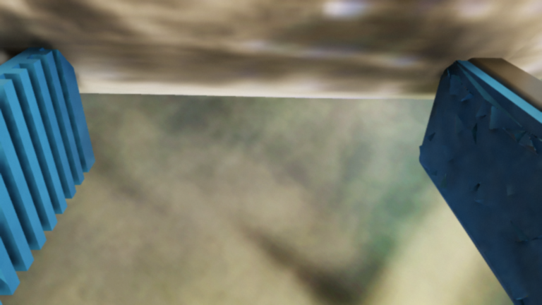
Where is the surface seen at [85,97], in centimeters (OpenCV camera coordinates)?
(-6.6, -2.0, 14.1)

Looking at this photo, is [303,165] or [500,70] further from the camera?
[303,165]

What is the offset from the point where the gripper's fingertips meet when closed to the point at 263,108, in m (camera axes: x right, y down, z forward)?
(0.000, -0.008, 0.070)

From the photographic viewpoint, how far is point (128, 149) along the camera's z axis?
13.6 cm

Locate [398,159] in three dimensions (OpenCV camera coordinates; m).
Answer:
(0.045, 0.002, 0.141)

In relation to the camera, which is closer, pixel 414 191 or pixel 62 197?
pixel 62 197

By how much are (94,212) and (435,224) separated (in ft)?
0.38

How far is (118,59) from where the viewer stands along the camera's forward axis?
0.07 metres

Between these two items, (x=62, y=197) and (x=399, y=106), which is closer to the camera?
(x=62, y=197)

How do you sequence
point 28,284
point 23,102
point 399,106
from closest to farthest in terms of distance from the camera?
point 23,102 < point 28,284 < point 399,106

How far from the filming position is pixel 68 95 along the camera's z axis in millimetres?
67

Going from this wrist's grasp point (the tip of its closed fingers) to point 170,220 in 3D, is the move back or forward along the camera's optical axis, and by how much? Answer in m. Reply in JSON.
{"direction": "forward", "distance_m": 0.057}

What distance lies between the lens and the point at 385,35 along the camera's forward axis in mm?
60

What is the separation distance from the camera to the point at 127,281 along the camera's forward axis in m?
0.12

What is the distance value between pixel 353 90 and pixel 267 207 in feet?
0.22

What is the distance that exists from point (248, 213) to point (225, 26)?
8.4 cm

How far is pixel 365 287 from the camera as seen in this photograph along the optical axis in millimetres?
128

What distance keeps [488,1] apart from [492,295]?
11.0cm

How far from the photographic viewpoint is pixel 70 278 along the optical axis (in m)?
0.12

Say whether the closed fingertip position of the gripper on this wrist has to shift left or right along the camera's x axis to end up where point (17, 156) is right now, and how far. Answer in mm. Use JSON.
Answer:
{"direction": "left", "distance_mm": 32}

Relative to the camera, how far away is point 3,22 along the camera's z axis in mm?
56

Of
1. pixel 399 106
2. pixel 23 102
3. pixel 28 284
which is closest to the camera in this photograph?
pixel 23 102

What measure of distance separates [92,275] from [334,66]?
0.336 feet

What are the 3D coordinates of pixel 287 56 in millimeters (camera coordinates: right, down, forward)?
(3, -16, 65)

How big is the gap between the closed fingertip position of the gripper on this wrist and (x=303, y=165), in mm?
67

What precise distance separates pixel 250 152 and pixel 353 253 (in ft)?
0.16

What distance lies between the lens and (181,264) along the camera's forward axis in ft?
0.42
